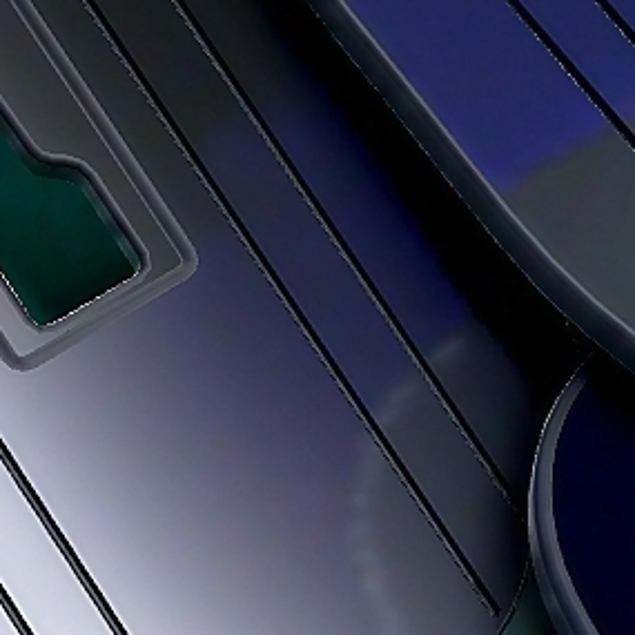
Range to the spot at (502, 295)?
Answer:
Looks like 21.0 in.
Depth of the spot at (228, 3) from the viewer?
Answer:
About 21.2 in from the camera.
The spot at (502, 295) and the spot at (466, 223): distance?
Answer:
It's about 0.3 in.
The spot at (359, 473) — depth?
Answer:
Maybe 20.6 in.
